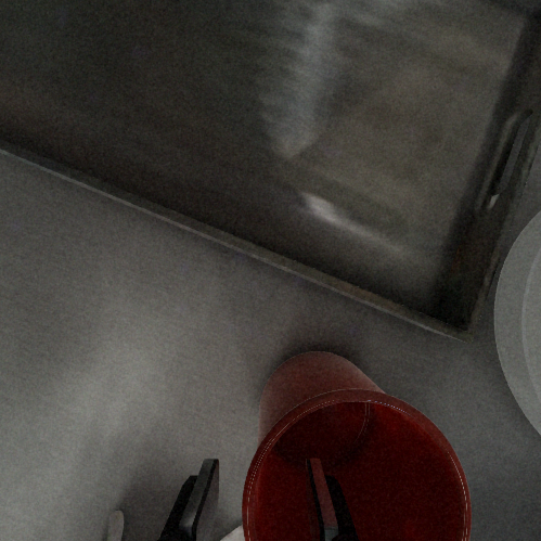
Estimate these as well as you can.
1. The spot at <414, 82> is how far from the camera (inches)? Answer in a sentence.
In this image, the depth of the spot at <414, 82> is roughly 7.4 inches.
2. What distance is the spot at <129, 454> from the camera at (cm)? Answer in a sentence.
The spot at <129, 454> is at a depth of 18.1 centimetres.
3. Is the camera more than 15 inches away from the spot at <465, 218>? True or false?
False
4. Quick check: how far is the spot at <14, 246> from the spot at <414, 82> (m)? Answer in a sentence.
The Euclidean distance from the spot at <14, 246> to the spot at <414, 82> measures 0.320 metres.
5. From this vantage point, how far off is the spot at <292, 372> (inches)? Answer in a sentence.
The z-distance from the camera to the spot at <292, 372> is 6.1 inches.
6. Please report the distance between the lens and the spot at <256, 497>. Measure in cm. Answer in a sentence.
From where the picture was taken, the spot at <256, 497> is about 10.8 centimetres away.
